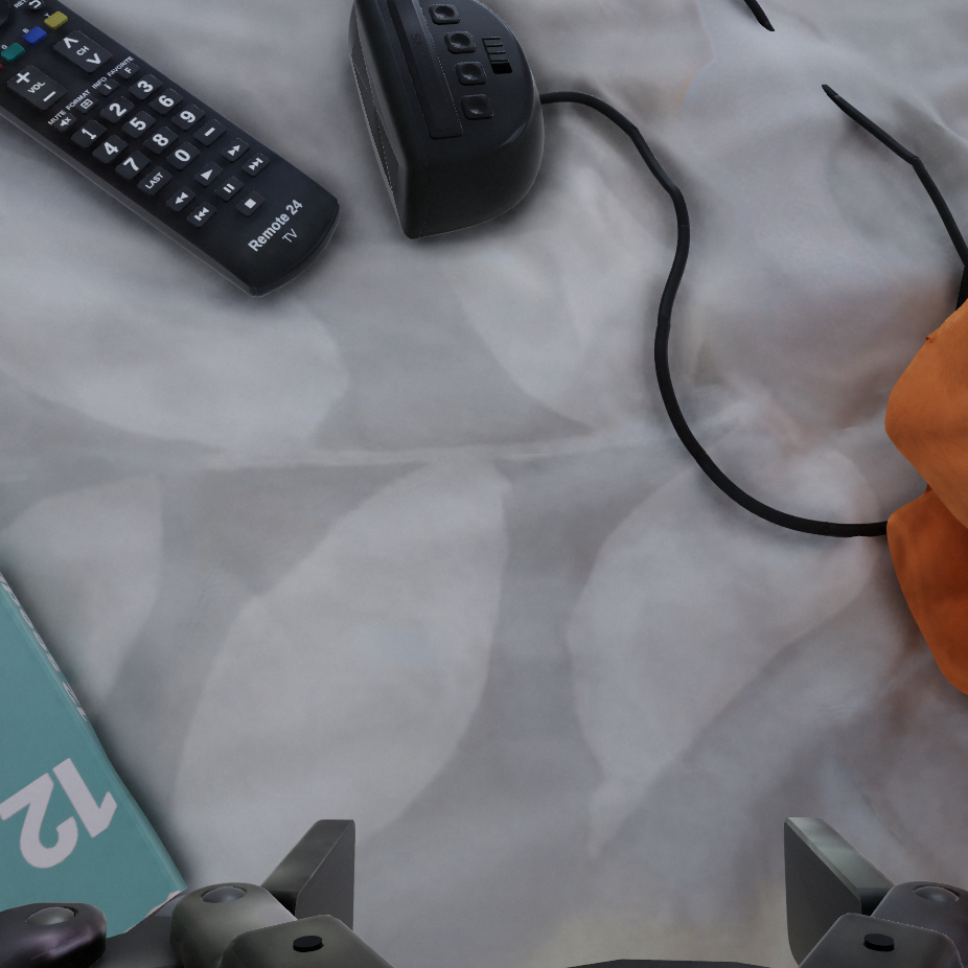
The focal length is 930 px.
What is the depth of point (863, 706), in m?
0.304
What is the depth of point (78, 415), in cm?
32.4
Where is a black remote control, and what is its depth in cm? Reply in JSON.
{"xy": [188, 185], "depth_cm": 34.4}
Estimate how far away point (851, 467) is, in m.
0.344
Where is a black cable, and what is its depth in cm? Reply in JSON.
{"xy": [780, 521], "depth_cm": 31.7}
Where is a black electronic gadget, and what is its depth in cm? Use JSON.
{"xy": [463, 124], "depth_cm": 34.2}
